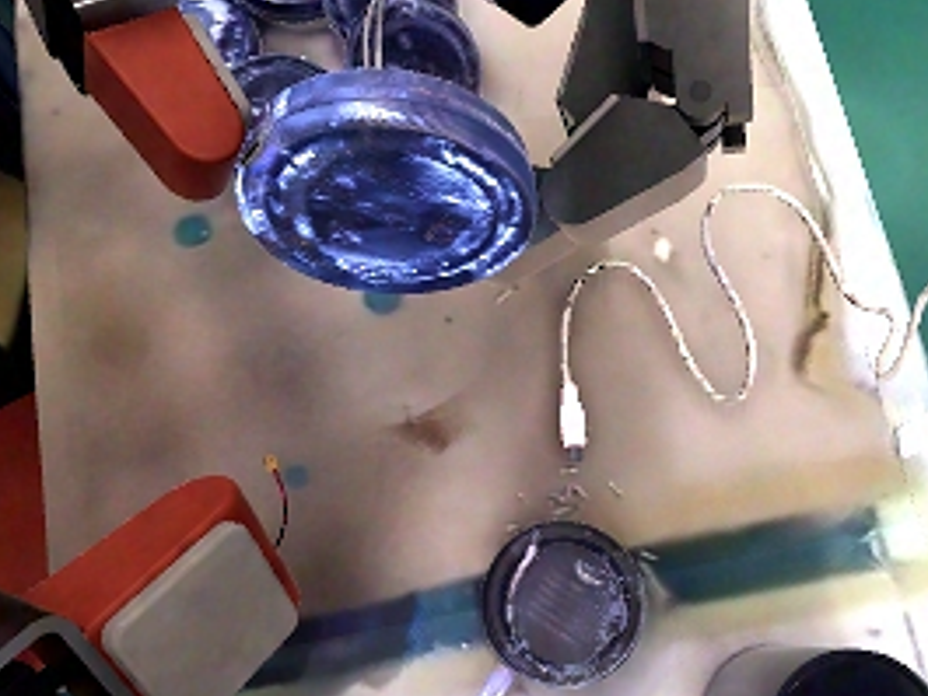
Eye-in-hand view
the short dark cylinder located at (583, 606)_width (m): 0.063
